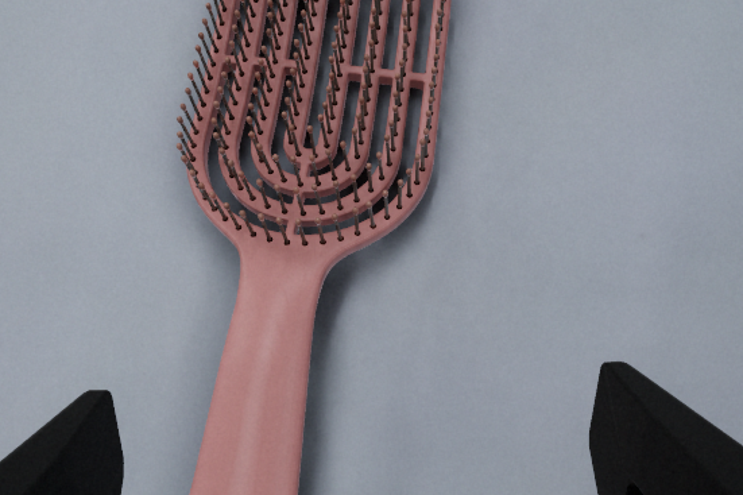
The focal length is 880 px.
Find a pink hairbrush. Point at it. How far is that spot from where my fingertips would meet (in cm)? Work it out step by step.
Where the fingertips would meet: at (357, 412), depth ≈ 11.3 cm
Pink hairbrush: at (236, 426), depth ≈ 20.6 cm
Forward = object depth − fingertip depth = 20.6 − 11.3 = 9.3 cm
Right of the fingertips ≈ -3.0 cm
Down from the fingertips ≈ 2.7 cm
Total distance = √(forward² + right² + down²) = √(9.3² + (-3.0)² + 2.7²) = 10.1 cm
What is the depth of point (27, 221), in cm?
25.3
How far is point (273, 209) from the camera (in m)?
0.24
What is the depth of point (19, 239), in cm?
25.1
